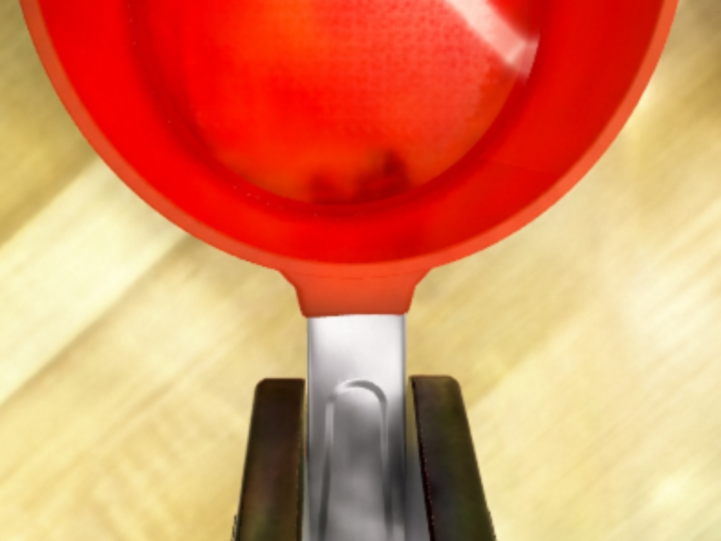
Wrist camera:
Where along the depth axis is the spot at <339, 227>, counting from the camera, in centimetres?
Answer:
Its depth is about 9.4 centimetres.
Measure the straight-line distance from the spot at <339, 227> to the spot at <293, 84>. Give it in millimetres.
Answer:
Straight line: 25 millimetres.
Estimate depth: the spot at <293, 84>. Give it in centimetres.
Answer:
Roughly 9.7 centimetres.
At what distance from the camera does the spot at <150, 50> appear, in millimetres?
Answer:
It's roughly 94 millimetres from the lens.
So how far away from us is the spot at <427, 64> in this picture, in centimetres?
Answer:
It's roughly 9.9 centimetres from the lens.
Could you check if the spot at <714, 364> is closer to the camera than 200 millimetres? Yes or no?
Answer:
Yes
